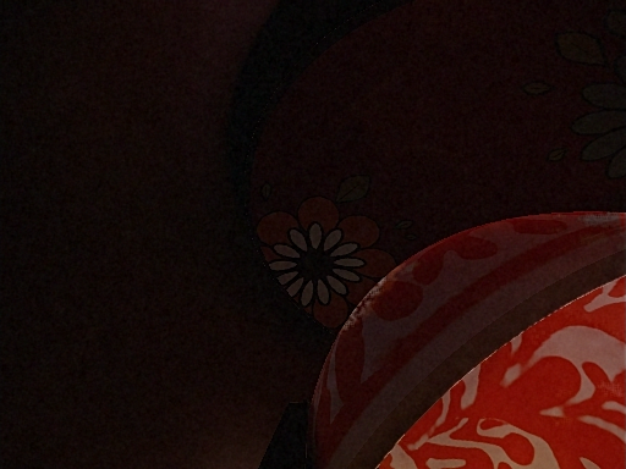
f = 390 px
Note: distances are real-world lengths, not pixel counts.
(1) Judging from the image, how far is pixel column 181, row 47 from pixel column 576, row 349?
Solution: They're about 5.3 in apart.
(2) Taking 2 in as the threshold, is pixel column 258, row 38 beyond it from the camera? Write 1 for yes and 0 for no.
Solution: 1
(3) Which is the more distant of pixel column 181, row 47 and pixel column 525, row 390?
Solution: Pixel column 525, row 390 is further away.
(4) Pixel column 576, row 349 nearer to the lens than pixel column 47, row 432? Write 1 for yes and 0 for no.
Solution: 0
